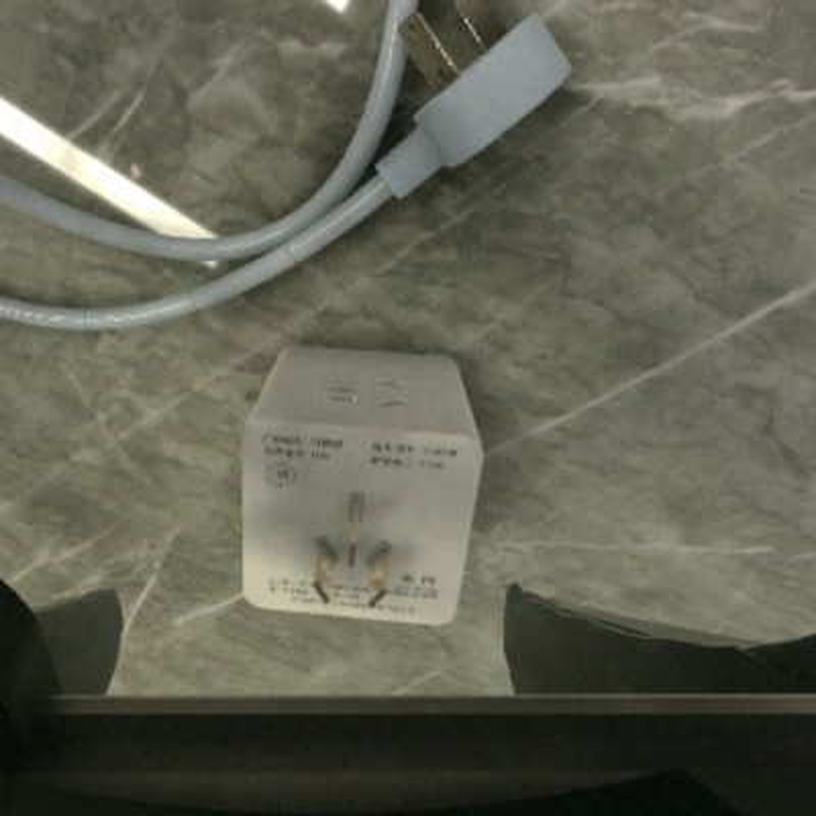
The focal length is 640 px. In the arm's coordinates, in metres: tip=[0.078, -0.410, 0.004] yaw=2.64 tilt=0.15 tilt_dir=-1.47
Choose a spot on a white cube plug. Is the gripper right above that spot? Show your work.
White cube plug: pixel (388, 525)
Where the gripper would land: (324, 487)
Offset right in the picture ≈ 0.017 m
Offset up in the picture ≈ -0.010 m
Picture right, in the arm's axes = (cos(yaw), sin(yaw)) = (cos(2.64), sin(2.64)) = (-0.877, 0.481)
Picture up, in the arm's axes = (-sin(yaw), cos(yaw)) = (-0.481, -0.877)
Move = offset right · picture right + offset up · picture up = 0.017 · (-0.877, 0.481) + (-0.010) · (-0.481, -0.877) = (-0.010, 0.017) m
Goal = tip + move = (0.078, -0.410) + (-0.010, 0.017) = (0.068, -0.393) m
Distance to move = √((-0.010)² + 0.017²) = 0.01972 m
Lined up (within 0.02 m)? 0.01972 < 0.02, so yes
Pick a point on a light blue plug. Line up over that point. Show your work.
Light blue plug: pixel (490, 96)
Where the gripper would land: (324, 487)
Offset right in the picture ≈ 0.036 m
Offset up in the picture ≈ 0.090 m
Picture right, in the arm's axes = (cos(yaw), sin(yaw)) = (cos(2.64), sin(2.64)) = (-0.877, 0.481)
Picture up, in the arm's axes = (-sin(yaw), cos(yaw)) = (-0.481, -0.877)
Move = offset right · picture right + offset up · picture up = 0.036 · (-0.877, 0.481) + 0.090 · (-0.481, -0.877) = (-0.075, -0.062) m
Goal = tip + move = (0.078, -0.410) + (-0.075, -0.062) = (0.003, -0.472) m
Distance to move = √((-0.075)² + (-0.062)²) = 0.097 m
Lined up already (within 0.02 m)? 0.097 ≥ 0.02, so no
